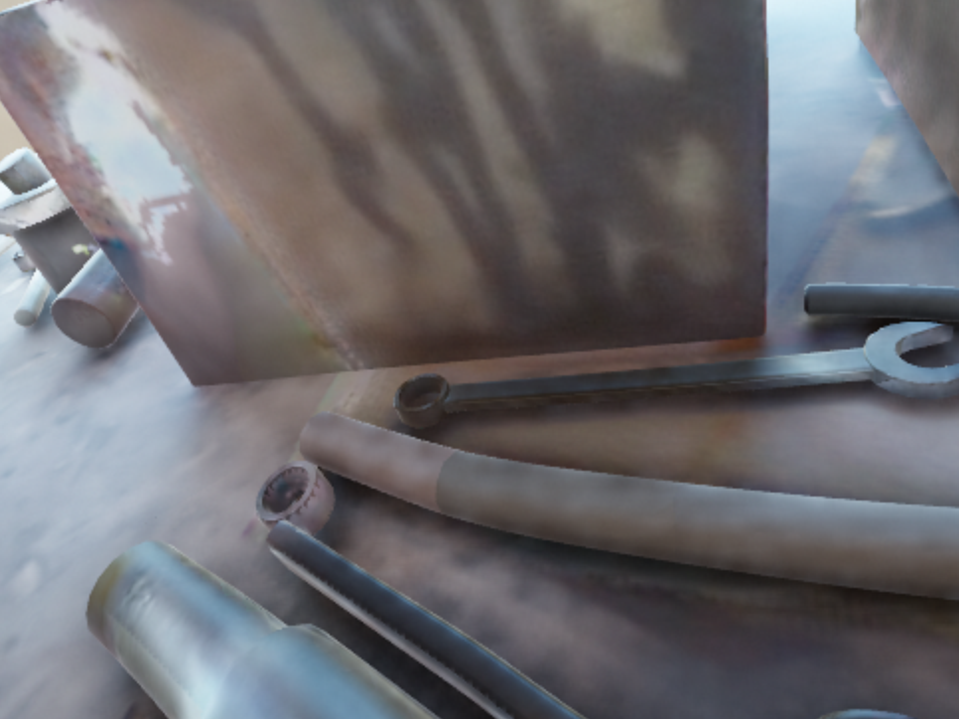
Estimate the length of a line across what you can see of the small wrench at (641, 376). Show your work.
Real span ≈ 8.8 cm
Opposite edges: (397, 390), (903, 361)
Span in the image = √((903 − 397)² + (390 − 361)²) = 507 px
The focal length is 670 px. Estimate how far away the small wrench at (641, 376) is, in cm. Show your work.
Depth = focal length × real span ÷ span in the image = 670 × 8.8 ÷ 507 = 11.6 cm
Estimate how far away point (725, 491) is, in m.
0.087
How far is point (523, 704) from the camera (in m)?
0.073
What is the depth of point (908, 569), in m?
0.075
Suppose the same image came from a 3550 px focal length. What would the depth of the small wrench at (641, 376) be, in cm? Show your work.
Depth = focal length × real span ÷ span in the image = 3550 × 8.8 ÷ 507 = 61.6 cm
